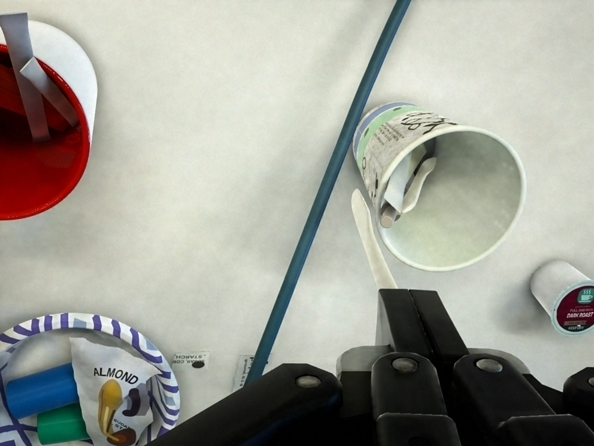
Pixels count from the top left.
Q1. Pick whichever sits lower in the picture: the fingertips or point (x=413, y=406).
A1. Point (x=413, y=406) is lower in the picture.

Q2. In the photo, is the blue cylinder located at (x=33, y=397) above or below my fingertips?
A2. The blue cylinder located at (x=33, y=397) appears below the fingertips in the photo.

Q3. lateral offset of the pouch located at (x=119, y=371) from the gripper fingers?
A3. 14.7 cm to the left, approximately.

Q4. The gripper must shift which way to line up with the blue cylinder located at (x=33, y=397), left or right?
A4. Left, I think.

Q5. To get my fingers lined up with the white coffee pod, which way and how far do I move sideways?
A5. Should be 18.6 cm to the right.

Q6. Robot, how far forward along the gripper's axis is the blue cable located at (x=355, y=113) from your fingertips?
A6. Around 25.6 cm forward.

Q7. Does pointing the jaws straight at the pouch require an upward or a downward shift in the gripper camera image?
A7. The gripper should go down.

